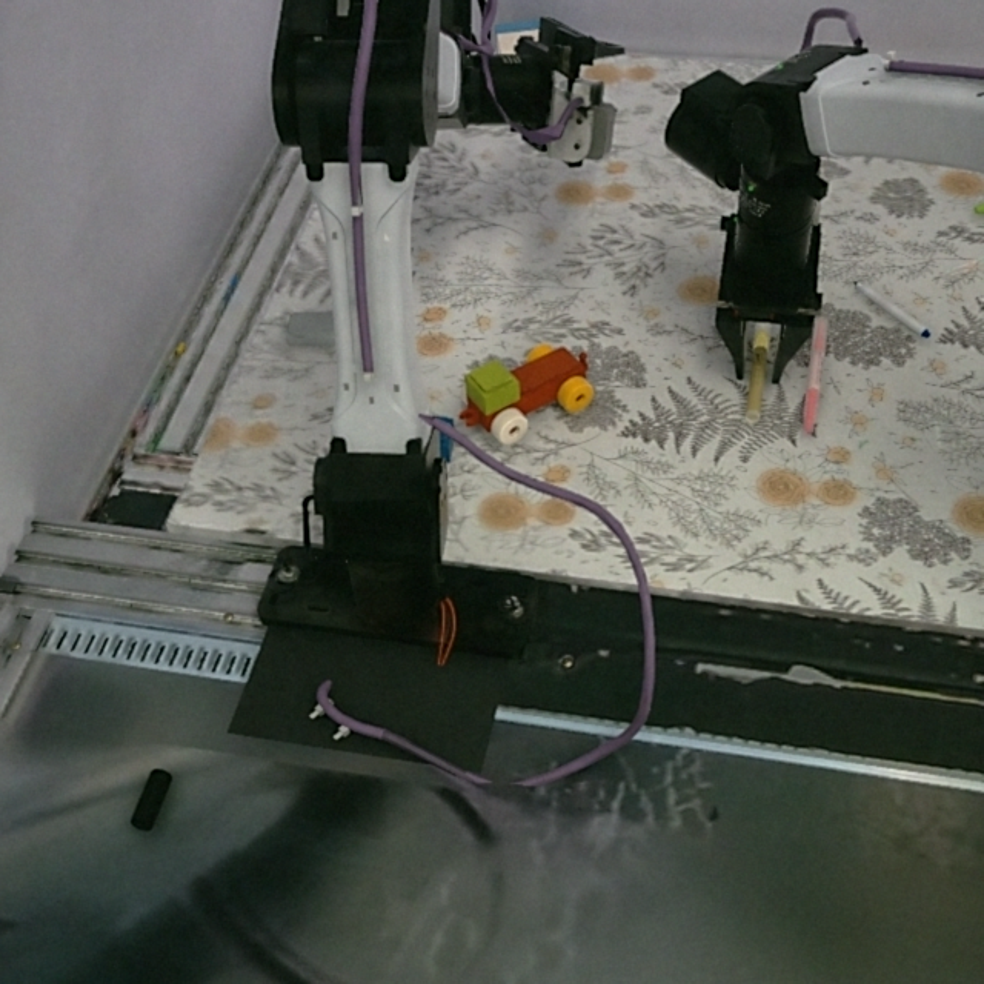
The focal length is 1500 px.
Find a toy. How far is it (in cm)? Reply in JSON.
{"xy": [498, 386], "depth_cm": 117.8}
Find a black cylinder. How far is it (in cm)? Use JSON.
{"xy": [156, 798], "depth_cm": 98.5}
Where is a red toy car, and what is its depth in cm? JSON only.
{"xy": [537, 375], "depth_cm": 120.9}
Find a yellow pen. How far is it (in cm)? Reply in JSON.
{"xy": [760, 357], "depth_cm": 124.0}
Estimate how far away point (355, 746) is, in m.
1.019
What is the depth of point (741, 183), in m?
1.101
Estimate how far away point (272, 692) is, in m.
1.053
